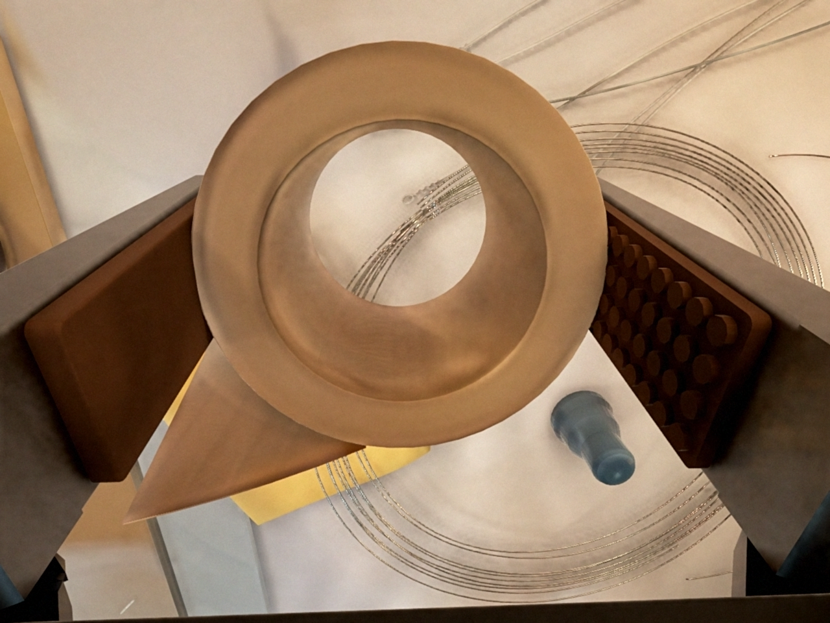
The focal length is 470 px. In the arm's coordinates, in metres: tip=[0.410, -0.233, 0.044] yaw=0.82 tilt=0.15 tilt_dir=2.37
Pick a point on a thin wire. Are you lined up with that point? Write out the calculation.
Thin wire: at (662, 74)
Where the gripper would land: (396, 186)
Error right in the picture ≈ 0.088 m
Error up in the picture ≈ 0.037 m
Picture right, in the arm's axes = (cos(yaw), sin(yaw)) = (cos(0.82), sin(0.82)) = (0.682, 0.731)
Picture up, in the arm's axes = (-sin(yaw), cos(yaw)) = (-0.731, 0.682)
Move = error right × picture right + error up × picture up = 0.088 × (0.682, 0.731) + 0.037 × (-0.731, 0.682) = (0.033, 0.090) m
Goal = tip + move = (0.410, -0.233) + (0.033, 0.090) = (0.443, -0.143) m
Distance to move = √(0.033² + 0.090²) = 0.096 m
Lined up (within 0.02 m)? 0.096 ≥ 0.02, so no
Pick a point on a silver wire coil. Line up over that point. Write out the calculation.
Silver wire coil: at (624, 567)
Where the gripper would land: (396, 186)
Error right in the picture ≈ 0.112 m
Error up in the picture ≈ -0.183 m
Picture right, in the arm's axes = (cos(yaw), sin(yaw)) = (cos(0.82), sin(0.82)) = (0.682, 0.731)
Picture up, in the arm's axes = (-sin(yaw), cos(yaw)) = (-0.731, 0.682)
Move = error right × picture right + error up × picture up = 0.112 × (0.682, 0.731) + (-0.183) × (-0.731, 0.682) = (0.210, -0.043) m
Goal = tip + move = (0.410, -0.233) + (0.210, -0.043) = (0.620, -0.276) m
Distance to move = √(0.210² + (-0.043)²) = 0.214 m
Lined up before the move (within 0.02 m)? 0.214 ≥ 0.02, so no
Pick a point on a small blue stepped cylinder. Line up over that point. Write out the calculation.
Small blue stepped cylinder: at (587, 405)
Where the gripper would land: (396, 186)
Error right in the picture ≈ 0.078 m
Error up in the picture ≈ -0.086 m
Picture right, in the arm's axes = (cos(yaw), sin(yaw)) = (cos(0.82), sin(0.82)) = (0.682, 0.731)
Picture up, in the arm's axes = (-sin(yaw), cos(yaw)) = (-0.731, 0.682)
Move = error right × picture right + error up × picture up = 0.078 × (0.682, 0.731) + (-0.086) × (-0.731, 0.682) = (0.116, -0.002) m
Goal = tip + move = (0.410, -0.233) + (0.116, -0.002) = (0.526, -0.235) m
Distance to move = √(0.116² + (-0.002)²) = 0.116 m
Lined up before the move (within 0.02 m)? 0.116 ≥ 0.02, so no
